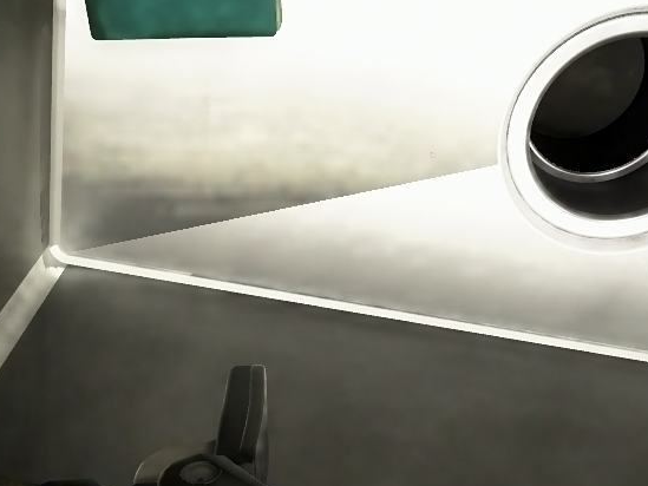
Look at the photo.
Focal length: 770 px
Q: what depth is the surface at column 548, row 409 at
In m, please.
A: 0.35 meters
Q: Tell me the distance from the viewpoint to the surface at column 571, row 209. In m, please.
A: 0.38 meters
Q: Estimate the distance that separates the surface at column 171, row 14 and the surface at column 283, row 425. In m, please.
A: 0.17 meters
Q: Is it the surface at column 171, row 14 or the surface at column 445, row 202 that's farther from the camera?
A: the surface at column 445, row 202
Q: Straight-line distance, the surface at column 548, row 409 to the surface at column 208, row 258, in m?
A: 0.18 meters
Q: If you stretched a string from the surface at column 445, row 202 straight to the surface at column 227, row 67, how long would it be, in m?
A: 0.12 meters
